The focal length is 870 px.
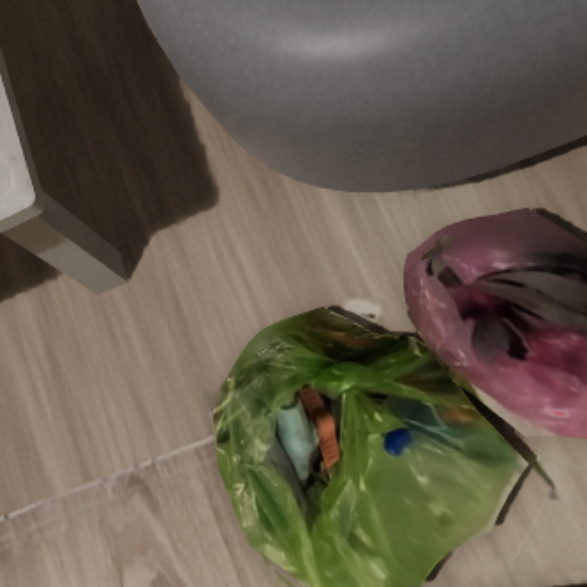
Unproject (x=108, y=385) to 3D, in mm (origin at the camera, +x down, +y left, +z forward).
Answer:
(90, 183, 846)

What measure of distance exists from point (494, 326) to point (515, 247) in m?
0.072

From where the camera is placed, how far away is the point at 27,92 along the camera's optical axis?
96.3 cm

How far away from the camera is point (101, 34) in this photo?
961 mm

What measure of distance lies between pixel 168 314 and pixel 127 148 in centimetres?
18.9

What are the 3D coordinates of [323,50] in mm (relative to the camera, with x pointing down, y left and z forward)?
(-163, -19, 614)

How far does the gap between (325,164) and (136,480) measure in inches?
13.47

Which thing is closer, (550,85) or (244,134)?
(550,85)

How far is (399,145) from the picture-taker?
0.673 meters

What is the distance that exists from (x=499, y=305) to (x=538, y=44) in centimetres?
20.0

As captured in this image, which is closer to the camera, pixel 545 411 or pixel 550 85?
pixel 550 85

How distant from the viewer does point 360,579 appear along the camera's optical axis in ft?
2.317

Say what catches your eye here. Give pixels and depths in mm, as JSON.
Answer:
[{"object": "green plastic bag", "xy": [302, 409], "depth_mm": 744}, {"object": "pink plastic bag", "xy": [510, 314], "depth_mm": 708}]

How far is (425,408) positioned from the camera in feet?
2.392

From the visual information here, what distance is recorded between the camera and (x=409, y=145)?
675mm

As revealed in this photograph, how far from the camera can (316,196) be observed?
0.852m

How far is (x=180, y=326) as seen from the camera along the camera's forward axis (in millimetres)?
846

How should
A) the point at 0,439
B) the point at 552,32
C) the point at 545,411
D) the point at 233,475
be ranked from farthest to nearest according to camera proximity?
the point at 0,439, the point at 233,475, the point at 545,411, the point at 552,32
